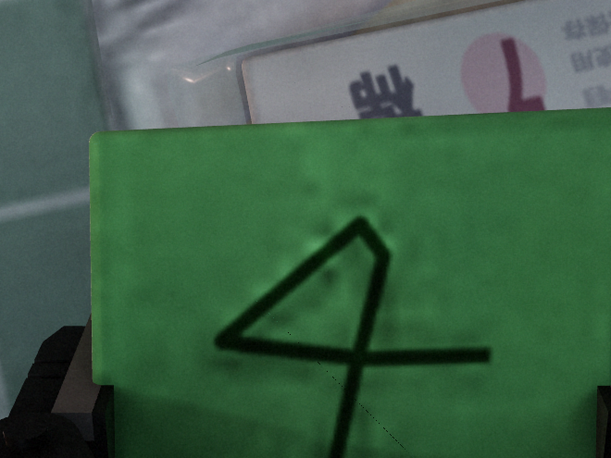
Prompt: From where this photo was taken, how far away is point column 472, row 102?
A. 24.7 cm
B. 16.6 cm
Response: A

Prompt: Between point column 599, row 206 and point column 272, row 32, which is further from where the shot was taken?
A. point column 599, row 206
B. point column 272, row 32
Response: B

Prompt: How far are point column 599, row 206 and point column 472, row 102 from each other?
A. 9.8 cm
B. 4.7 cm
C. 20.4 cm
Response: A

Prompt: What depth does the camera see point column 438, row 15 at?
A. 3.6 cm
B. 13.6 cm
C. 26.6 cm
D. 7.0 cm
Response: C

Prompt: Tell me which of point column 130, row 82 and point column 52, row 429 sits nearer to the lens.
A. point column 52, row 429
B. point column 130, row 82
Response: A

